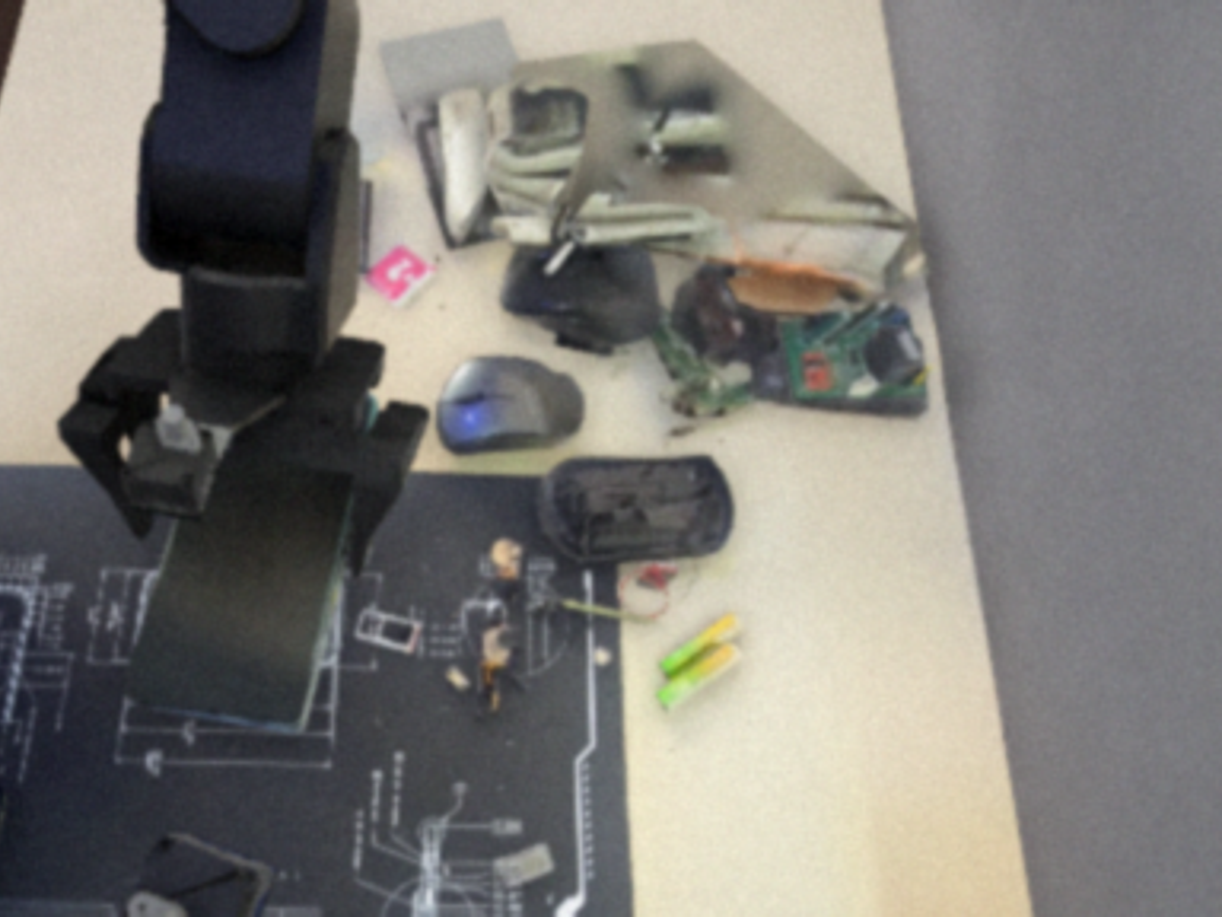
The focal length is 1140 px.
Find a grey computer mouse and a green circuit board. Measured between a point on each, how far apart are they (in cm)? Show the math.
Grey computer mouse: pixel (523, 418), depth ≈ 55.7 cm
Green circuit board: pixel (860, 348), depth ≈ 58.9 cm
Gap across the image ≈ 18.0 cm
Depth gap = 58.9 - 55.7 = 3.2 cm
Straight-line distance = sqrt(gap across the image^2 + depth gap^2) = sqrt(18.0^2 + 3.2^2) = 18.3 cm
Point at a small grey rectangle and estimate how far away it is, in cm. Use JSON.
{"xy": [520, 864], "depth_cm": 49.1}
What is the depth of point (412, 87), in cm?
68.1
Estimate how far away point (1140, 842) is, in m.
0.41
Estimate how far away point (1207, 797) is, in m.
0.38
